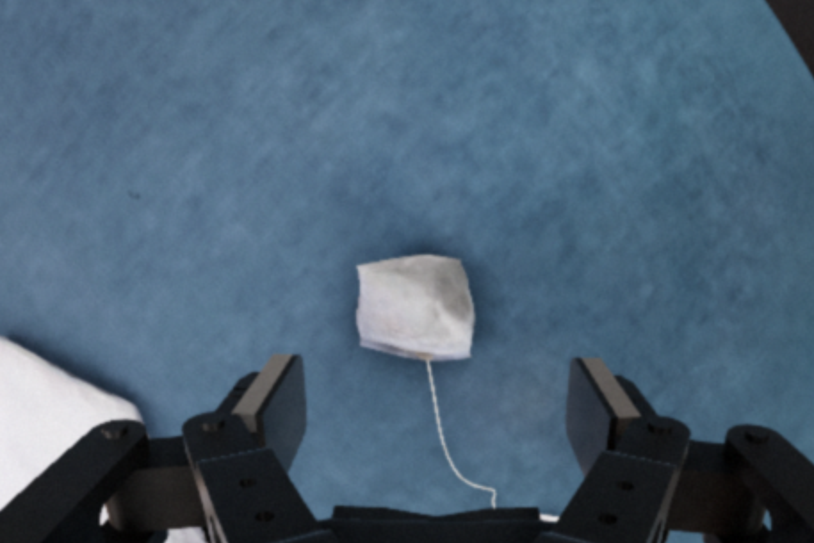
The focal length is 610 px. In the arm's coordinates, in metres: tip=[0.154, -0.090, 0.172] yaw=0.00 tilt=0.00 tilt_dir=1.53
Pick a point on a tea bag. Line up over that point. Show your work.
Tea bag: at (410, 310)
Going straight down, the gripper lands at: (436, 302)
Error right in the image ≈ -0.010 m
Error up in the image ≈ -0.001 m
Image right, in the arm's axes = (cos(yaw), sin(yaw)) = (cos(0.00), sin(0.00)) = (1.000, 0.000)
Image up, in the arm's axes = (-sin(yaw), cos(yaw)) = (0.000, 1.000)
Move = error right · image right + error up · image up = -0.010 · (1.000, 0.000) + (-0.001) · (0.000, 1.000) = (-0.010, -0.001) m
Goal = tip + move = (0.154, -0.090) + (-0.010, -0.001) = (0.144, -0.091) m
Length of the move = √((-0.010)² + (-0.001)²) = 0.010 m
Already lined up (within 0.02 m)? 0.010 < 0.02, so yes
